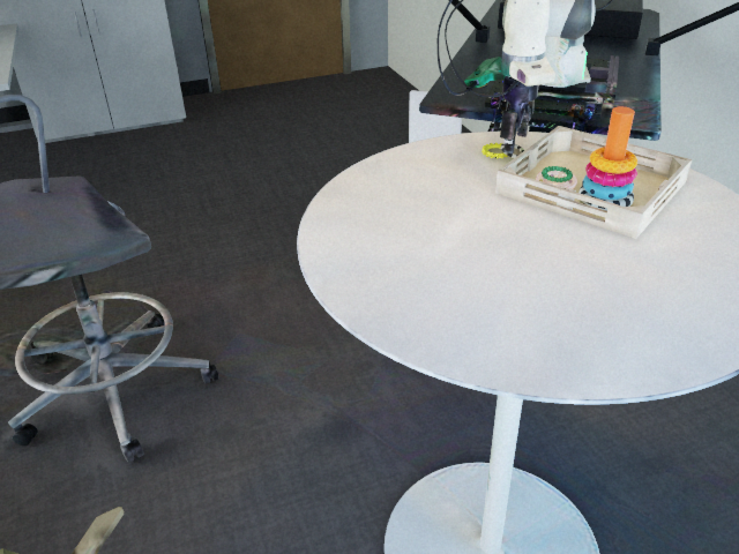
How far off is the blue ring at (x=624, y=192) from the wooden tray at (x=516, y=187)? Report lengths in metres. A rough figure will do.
0.2
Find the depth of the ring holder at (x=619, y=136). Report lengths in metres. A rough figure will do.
1.3
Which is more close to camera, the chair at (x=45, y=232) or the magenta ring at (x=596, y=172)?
magenta ring
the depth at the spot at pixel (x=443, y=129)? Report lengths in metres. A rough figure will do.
2.7
